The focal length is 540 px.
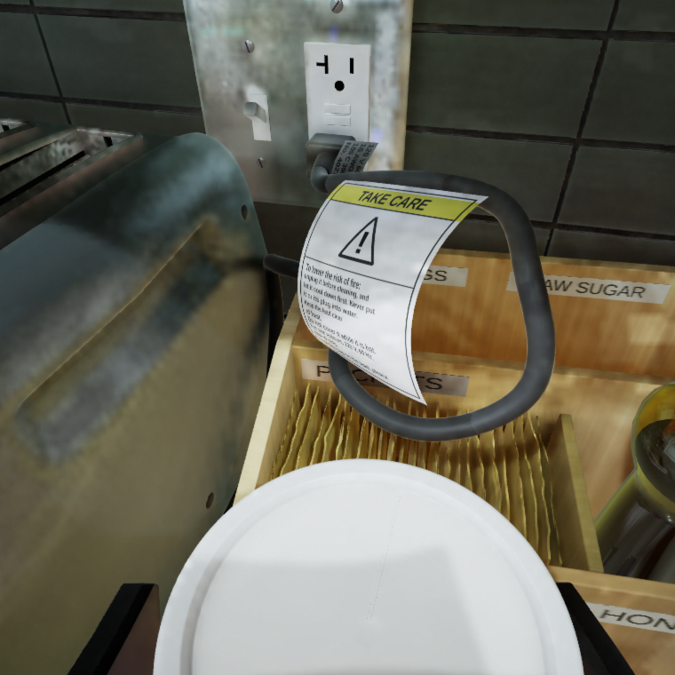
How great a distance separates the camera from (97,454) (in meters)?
0.176

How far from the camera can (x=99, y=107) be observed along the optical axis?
12.85 inches

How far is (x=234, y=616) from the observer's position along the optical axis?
104 millimetres

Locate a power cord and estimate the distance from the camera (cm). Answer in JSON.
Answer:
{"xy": [352, 247], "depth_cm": 18.5}

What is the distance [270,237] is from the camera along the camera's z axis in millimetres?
356

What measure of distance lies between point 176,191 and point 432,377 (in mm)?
129

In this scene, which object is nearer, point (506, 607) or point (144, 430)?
point (506, 607)

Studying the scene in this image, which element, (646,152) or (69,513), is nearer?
(69,513)

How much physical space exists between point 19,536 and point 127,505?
4.7 cm

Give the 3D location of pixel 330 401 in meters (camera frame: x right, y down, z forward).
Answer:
(-0.003, 0.030, 0.252)

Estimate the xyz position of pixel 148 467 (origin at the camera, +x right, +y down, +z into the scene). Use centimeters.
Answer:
(-7.1, 4.9, 20.5)

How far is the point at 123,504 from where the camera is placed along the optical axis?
0.194m

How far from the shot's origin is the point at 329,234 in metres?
0.195

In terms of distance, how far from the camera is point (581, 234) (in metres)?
0.302

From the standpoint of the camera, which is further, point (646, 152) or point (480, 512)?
point (646, 152)

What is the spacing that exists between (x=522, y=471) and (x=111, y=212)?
182mm

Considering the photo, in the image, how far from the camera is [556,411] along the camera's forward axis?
23.5 centimetres

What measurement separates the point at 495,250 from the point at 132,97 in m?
0.231
